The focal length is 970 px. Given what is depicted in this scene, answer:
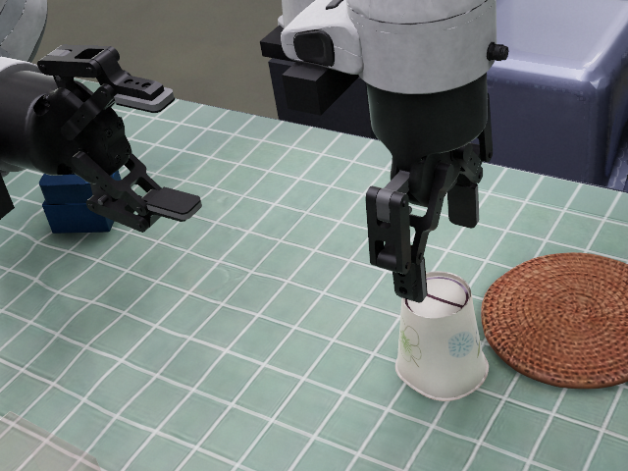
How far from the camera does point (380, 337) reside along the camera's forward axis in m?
0.81

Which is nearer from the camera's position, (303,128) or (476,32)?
(476,32)

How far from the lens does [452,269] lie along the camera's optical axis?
2.846 feet

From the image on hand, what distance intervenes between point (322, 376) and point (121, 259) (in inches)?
10.48

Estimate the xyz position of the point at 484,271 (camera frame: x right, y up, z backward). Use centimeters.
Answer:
(15.1, -3.2, -86.0)

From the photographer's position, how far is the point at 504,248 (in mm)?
880

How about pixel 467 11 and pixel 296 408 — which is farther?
pixel 296 408

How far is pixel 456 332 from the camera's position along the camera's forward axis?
28.18 inches

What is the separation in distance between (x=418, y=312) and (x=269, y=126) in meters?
0.44

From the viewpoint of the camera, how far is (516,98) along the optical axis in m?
1.10

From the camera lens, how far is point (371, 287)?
0.86 metres

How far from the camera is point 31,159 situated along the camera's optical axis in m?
0.72

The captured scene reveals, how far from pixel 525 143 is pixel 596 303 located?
0.37m

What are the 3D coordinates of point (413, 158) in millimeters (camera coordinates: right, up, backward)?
(62, 48, -603)

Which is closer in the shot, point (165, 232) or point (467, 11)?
point (467, 11)

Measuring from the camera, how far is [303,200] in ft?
3.21

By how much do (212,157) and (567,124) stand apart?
0.40m
